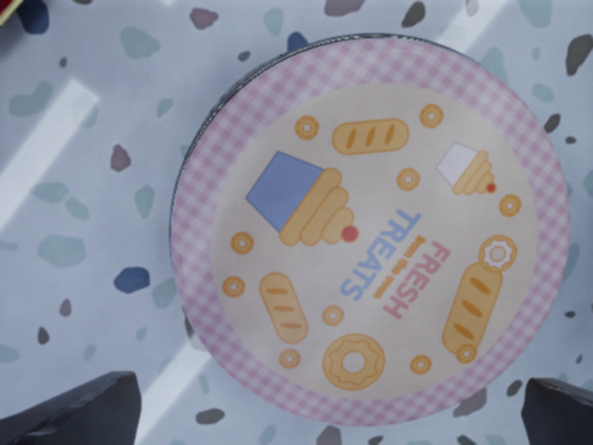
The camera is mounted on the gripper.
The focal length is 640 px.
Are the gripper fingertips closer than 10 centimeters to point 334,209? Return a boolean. True
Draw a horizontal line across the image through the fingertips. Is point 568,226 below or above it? Above
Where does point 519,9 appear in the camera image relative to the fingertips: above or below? Above
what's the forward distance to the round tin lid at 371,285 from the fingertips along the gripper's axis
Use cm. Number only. 6.5
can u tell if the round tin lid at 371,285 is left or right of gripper right
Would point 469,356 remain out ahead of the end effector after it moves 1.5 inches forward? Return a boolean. True
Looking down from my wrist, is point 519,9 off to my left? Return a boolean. False
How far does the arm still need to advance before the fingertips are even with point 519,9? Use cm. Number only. 18.1
